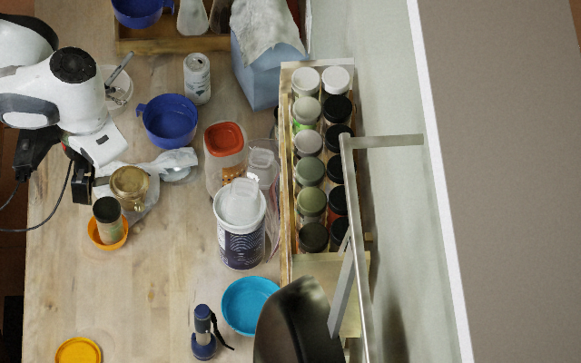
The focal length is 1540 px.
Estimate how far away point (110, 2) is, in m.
3.111
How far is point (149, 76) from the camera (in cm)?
301.9
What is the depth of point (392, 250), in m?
1.881
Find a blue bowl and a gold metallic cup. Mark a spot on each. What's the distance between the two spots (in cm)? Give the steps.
Blue bowl: pixel (167, 127), depth ≈ 295.3 cm
Gold metallic cup: pixel (134, 180), depth ≈ 281.2 cm
Offset across the image ≈ 11.2 cm
Depth offset = 295.3 − 281.2 = 14.1 cm
Total distance = √(offset across the image² + depth offset²) = √(11.2² + 14.1²) = 18.0 cm
